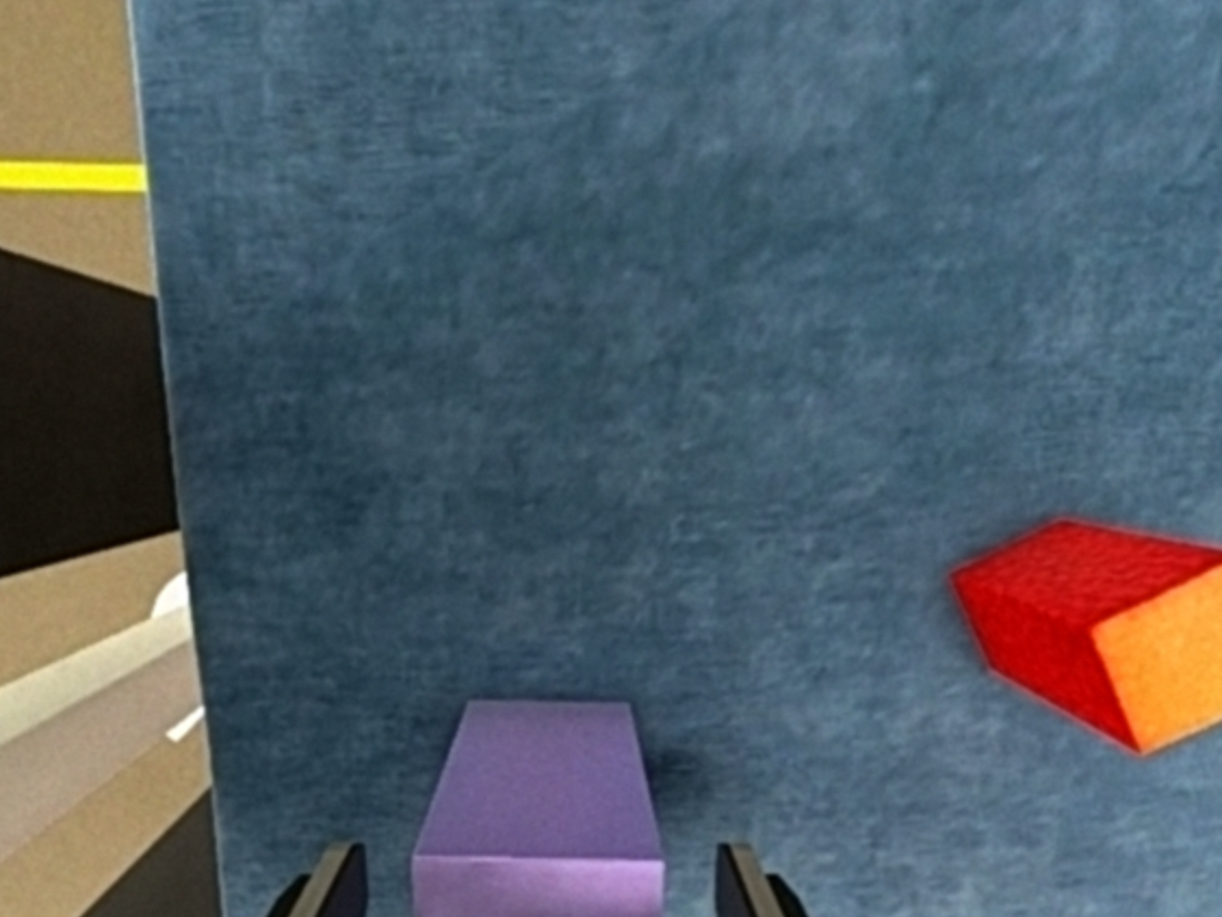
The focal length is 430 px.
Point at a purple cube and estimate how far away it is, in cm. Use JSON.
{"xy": [516, 902], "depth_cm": 8.5}
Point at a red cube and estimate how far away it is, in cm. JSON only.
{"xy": [1134, 655], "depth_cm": 9.3}
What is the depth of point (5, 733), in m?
0.294
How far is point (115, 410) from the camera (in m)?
0.229
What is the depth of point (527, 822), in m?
0.092
